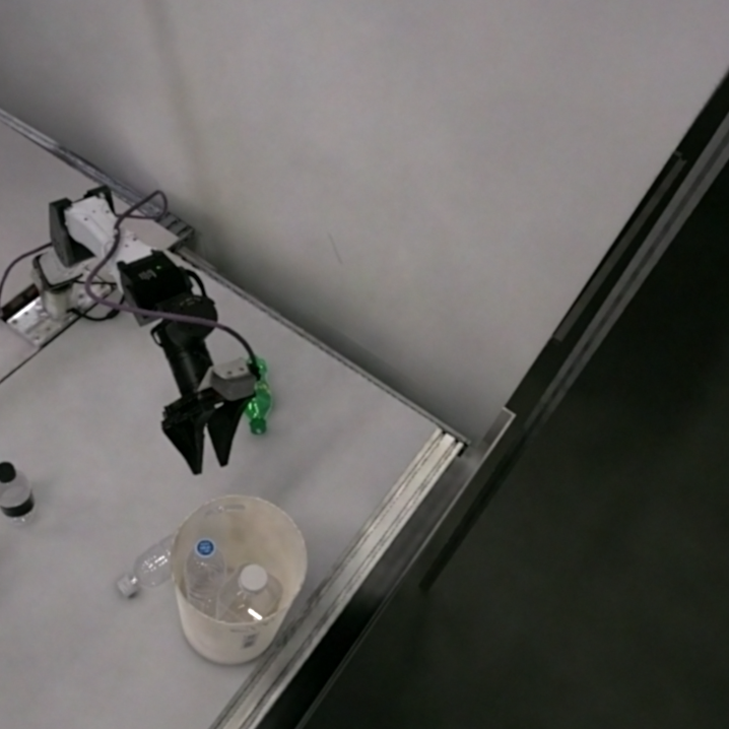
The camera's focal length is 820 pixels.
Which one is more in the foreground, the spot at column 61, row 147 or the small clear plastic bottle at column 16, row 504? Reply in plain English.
The small clear plastic bottle at column 16, row 504, it seems.

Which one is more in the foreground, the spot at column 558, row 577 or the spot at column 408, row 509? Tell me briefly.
The spot at column 408, row 509, it seems.

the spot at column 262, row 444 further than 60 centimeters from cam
yes

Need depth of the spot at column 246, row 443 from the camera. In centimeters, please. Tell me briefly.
Somewhere near 151 centimeters.

